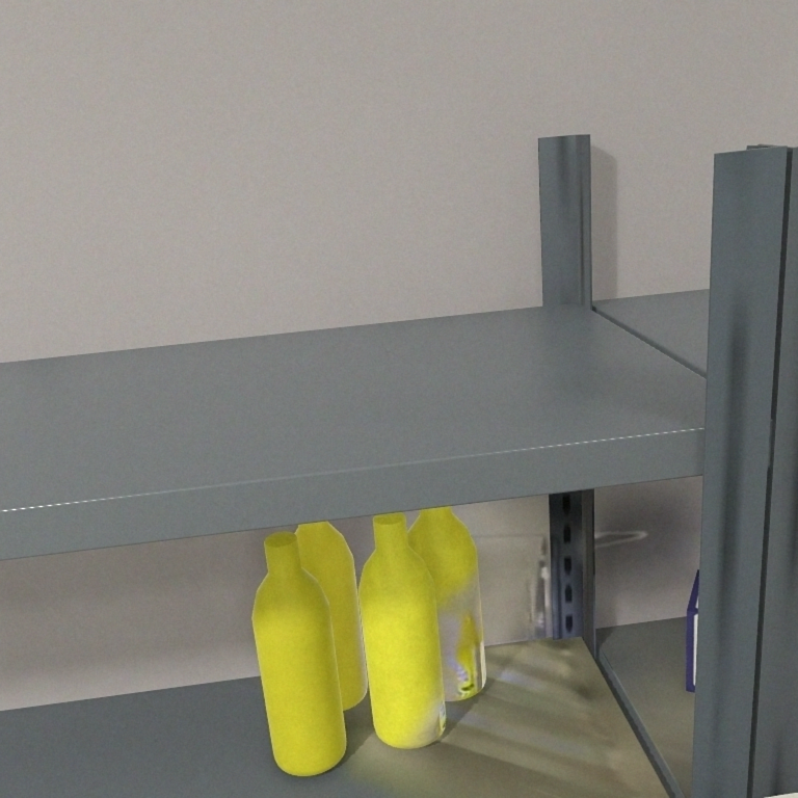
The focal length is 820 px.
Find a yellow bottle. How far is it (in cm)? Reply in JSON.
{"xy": [294, 666], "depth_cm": 73.5}
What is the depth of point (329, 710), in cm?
76.5
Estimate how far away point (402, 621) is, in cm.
75.2
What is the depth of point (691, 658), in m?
0.831
